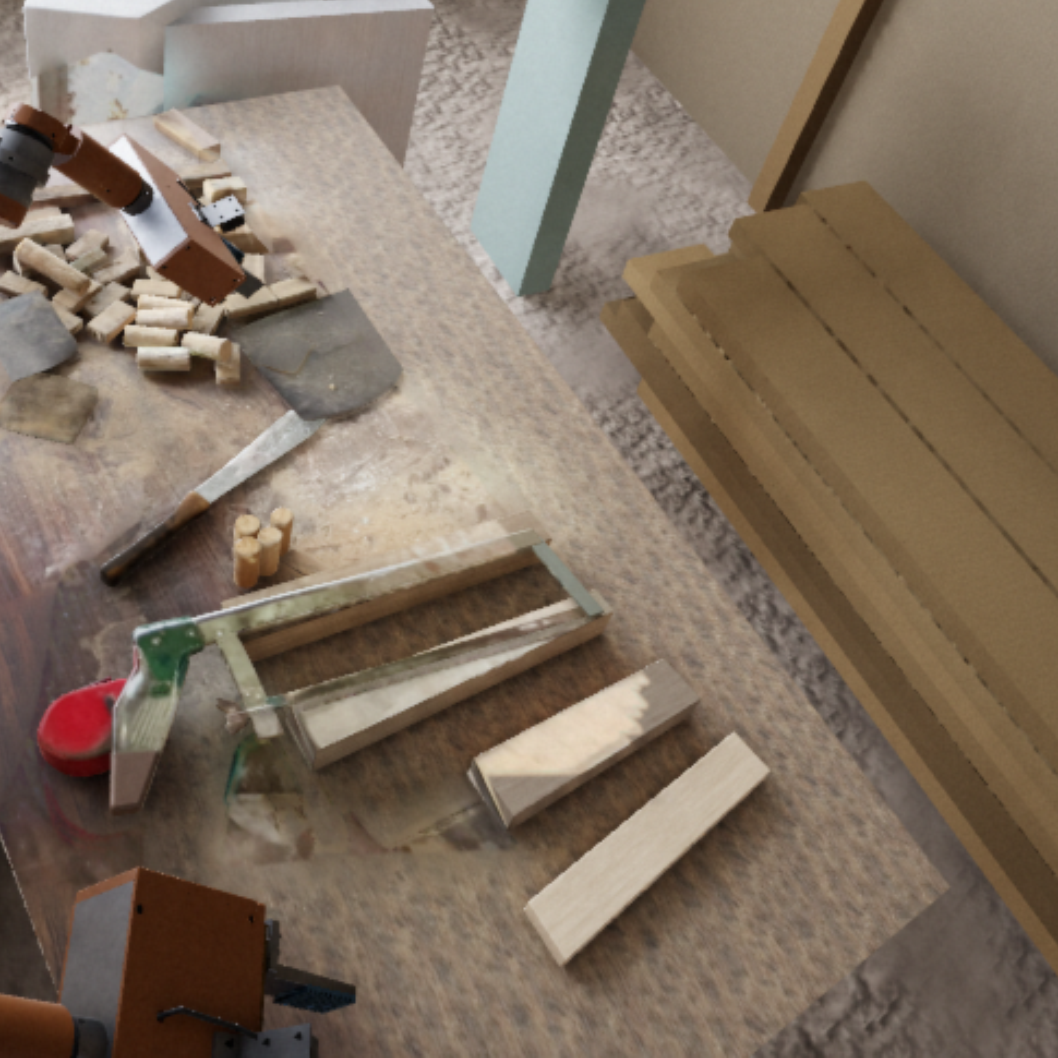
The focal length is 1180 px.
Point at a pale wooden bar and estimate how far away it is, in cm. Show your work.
Location: (716, 788)
Edge pixels: (624, 823), (667, 870)
Size in pixels = √((667 - 624)² + (870 - 823)²) = 64 px
Actual size ≈ 4.9 cm
Depth = focal length · actual size / size in pixels = 1180 · 4.9 / 64 = 90.3 cm
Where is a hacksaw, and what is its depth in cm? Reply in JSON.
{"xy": [131, 725], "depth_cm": 87.8}
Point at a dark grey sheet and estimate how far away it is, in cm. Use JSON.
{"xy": [315, 376], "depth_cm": 121.0}
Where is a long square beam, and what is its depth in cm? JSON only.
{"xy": [260, 644], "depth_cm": 96.7}
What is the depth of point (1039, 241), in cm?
231.7
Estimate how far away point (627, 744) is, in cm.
99.0
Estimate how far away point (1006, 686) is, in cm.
172.0
